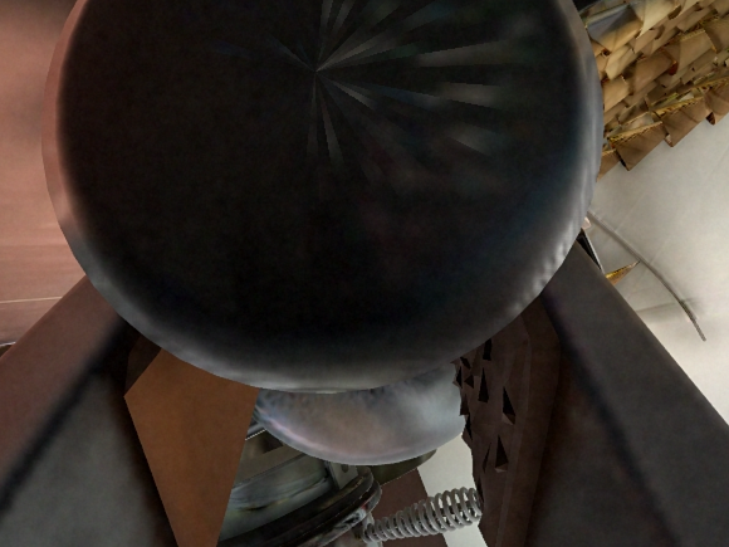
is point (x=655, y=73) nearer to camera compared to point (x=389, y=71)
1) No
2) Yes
1)

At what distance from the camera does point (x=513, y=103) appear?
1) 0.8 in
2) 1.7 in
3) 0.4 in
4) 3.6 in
1)

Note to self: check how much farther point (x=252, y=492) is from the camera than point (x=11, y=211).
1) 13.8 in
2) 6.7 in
1)

